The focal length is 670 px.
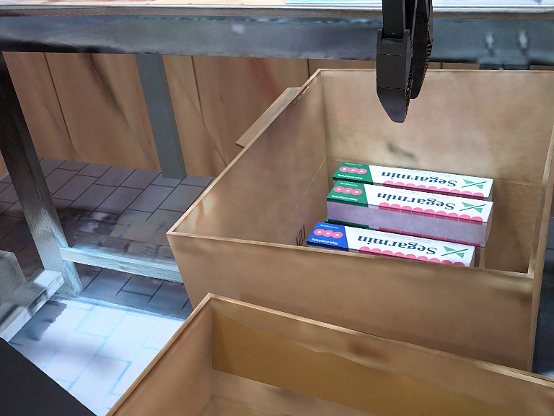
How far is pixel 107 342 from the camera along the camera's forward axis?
165.8cm

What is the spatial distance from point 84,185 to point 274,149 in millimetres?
1691

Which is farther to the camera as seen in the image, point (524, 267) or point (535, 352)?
point (535, 352)

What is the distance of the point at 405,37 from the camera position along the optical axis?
1.874 feet

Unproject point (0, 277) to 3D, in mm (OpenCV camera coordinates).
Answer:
(-680, 171, 1657)

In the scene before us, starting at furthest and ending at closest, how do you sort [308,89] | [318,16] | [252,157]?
[318,16]
[308,89]
[252,157]

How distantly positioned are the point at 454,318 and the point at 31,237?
1.812 meters

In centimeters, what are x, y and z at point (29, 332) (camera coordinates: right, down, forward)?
(-63.1, 31.7, 171.7)

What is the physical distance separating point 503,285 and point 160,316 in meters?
1.345

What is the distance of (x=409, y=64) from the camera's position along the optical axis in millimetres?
591

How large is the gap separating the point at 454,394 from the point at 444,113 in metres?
0.431

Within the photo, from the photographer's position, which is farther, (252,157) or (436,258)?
(436,258)

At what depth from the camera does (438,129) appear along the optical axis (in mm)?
834

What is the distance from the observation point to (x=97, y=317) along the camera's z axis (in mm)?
1739

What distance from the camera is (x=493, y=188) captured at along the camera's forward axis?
0.848m

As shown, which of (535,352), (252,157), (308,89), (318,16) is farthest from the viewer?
(535,352)

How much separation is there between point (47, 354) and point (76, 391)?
0.529 ft

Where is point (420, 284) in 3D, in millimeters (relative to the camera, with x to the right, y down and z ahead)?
(106, 57, 498)

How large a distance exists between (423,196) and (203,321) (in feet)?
1.289

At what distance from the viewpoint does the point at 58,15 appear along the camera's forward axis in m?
1.241

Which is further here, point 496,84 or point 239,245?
point 496,84

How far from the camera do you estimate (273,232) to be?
2.483 ft

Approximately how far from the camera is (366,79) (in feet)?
2.753
